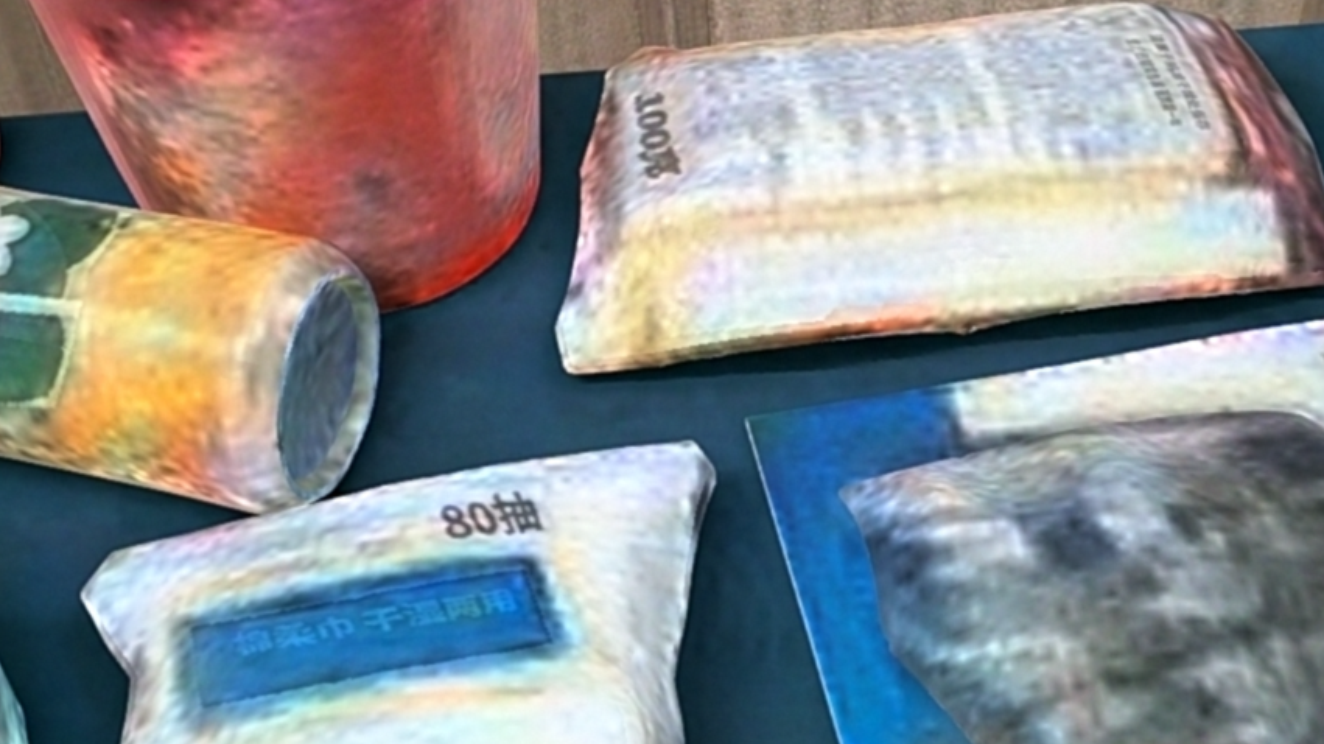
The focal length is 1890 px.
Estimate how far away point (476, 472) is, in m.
0.352
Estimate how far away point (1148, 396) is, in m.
0.373
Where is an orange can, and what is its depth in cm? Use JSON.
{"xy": [137, 377], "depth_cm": 34.3}
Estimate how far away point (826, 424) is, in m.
0.375
